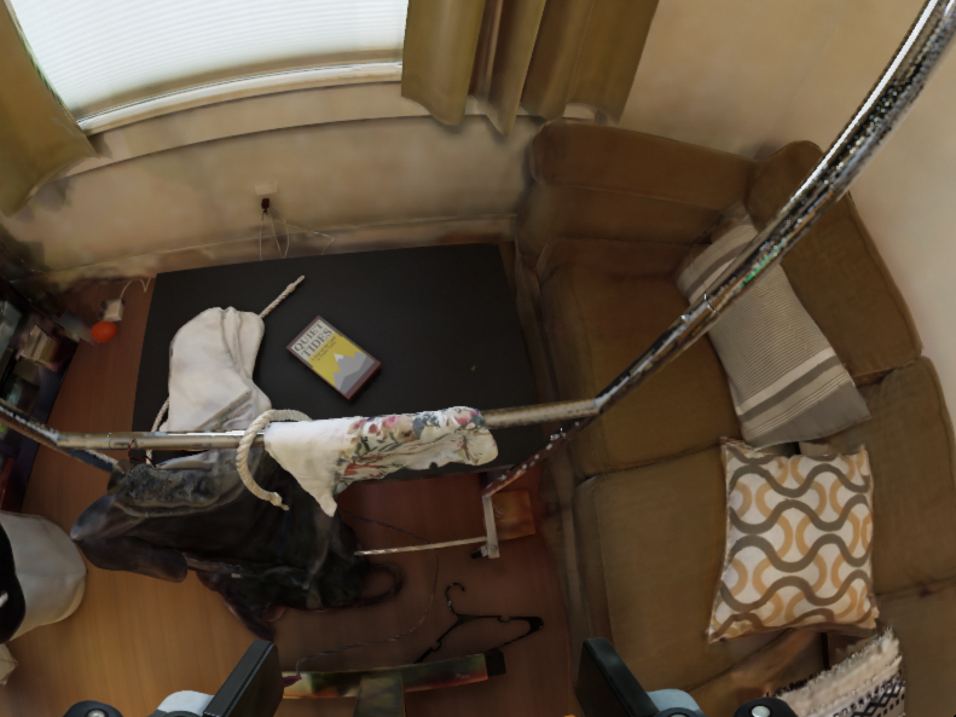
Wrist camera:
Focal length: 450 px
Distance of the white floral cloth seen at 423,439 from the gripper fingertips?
~36.5 centimeters.
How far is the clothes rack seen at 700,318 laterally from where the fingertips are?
21.4 centimeters right.
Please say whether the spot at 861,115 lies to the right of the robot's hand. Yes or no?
Yes.
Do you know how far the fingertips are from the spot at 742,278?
~29.5 centimeters.
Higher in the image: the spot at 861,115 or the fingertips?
The spot at 861,115.
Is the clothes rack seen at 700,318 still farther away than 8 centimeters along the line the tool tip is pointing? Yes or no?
Yes.
